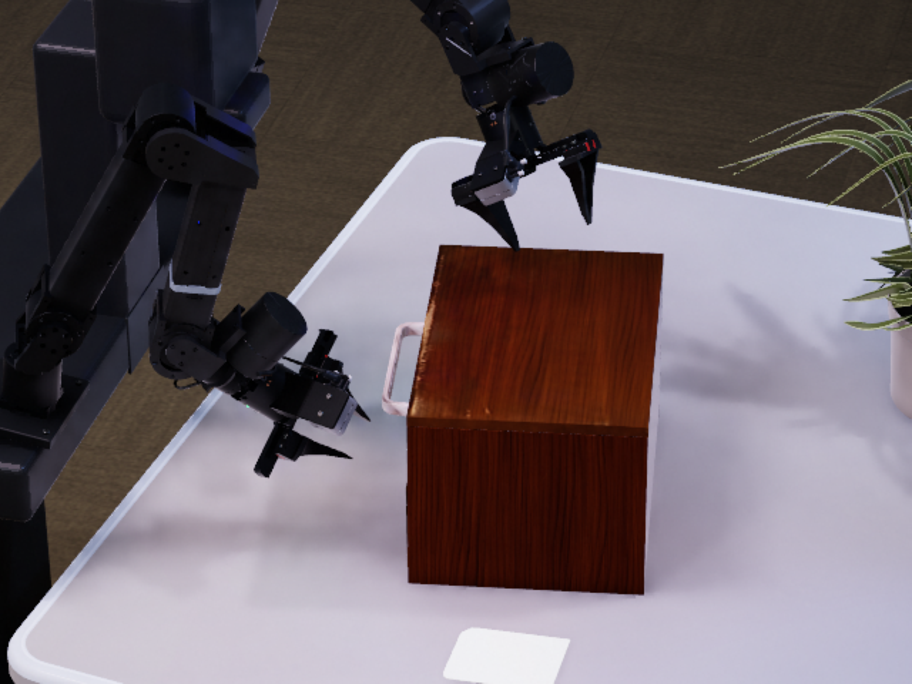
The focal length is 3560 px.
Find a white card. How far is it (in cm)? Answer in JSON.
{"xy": [513, 649], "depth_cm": 368.3}
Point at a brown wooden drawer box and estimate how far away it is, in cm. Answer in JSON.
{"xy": [502, 361], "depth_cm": 376.4}
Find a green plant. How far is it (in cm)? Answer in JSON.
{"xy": [901, 355], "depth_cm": 400.9}
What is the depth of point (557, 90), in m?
3.785
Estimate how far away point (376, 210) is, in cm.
447.1
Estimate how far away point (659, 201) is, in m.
4.474
